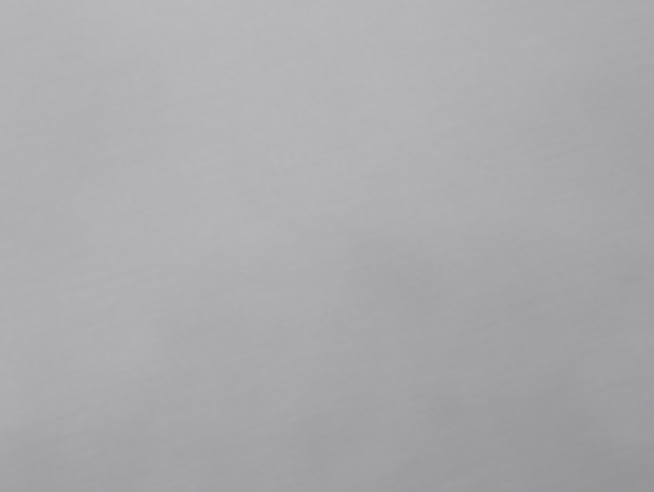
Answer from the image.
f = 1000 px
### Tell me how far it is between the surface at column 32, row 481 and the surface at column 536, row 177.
12.0 centimeters

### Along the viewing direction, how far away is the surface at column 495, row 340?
20.0 centimeters

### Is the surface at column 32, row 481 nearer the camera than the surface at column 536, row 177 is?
yes

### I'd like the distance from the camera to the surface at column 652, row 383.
19.8 centimeters

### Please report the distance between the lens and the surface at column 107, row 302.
19.6 centimeters

